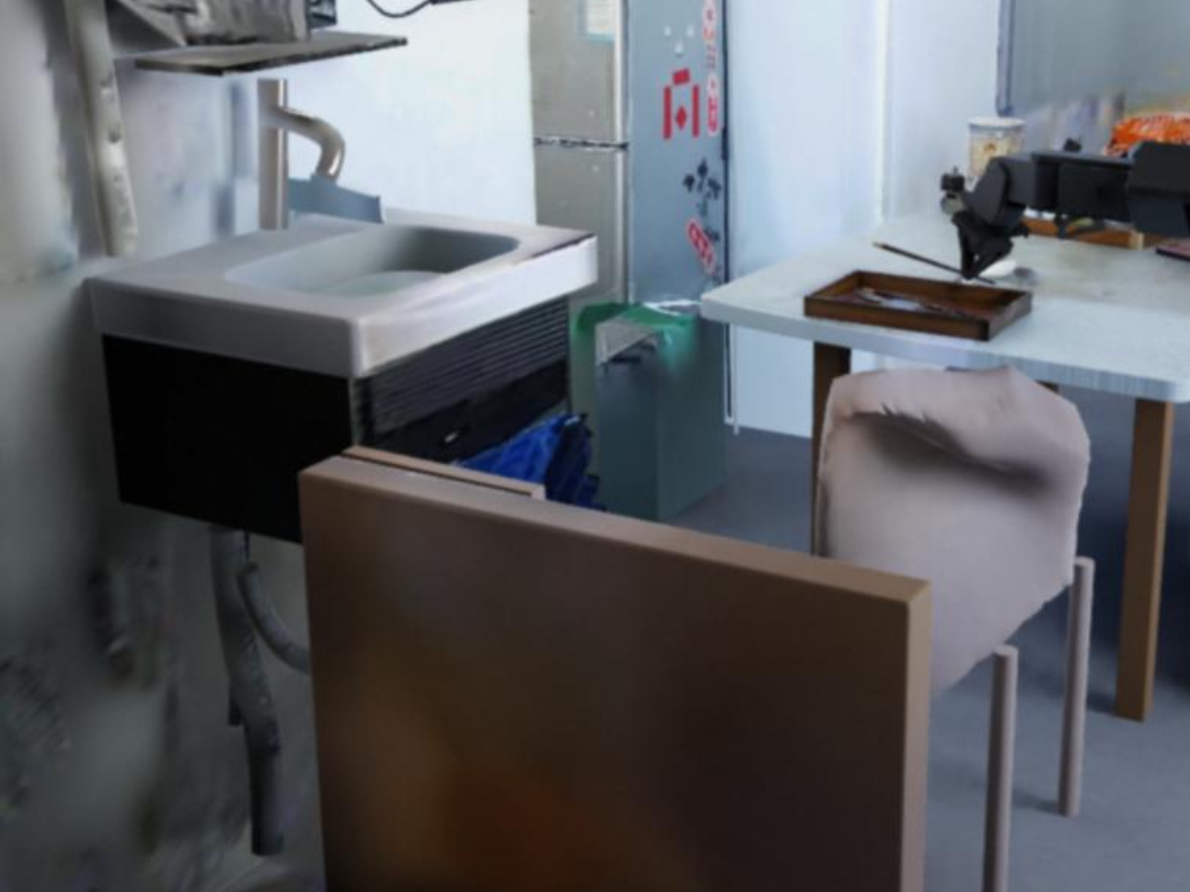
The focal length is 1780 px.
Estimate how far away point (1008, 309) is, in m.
2.483
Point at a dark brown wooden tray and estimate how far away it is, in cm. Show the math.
Position in the image: (996, 312)
Opposite edges: (812, 291), (1020, 318)
Size in pixels = √((1020 - 812)² + (318 - 291)²) = 210 px
Actual size ≈ 30.1 cm
Distance = focal length · actual size / size in pixels = 1780 · 30.1 / 210 = 255.1 cm
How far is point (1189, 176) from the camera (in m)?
2.227
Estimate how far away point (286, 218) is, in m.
1.955
